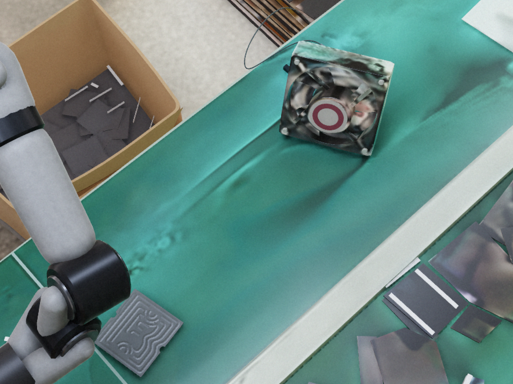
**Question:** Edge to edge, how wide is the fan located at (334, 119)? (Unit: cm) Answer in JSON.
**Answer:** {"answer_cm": 13}

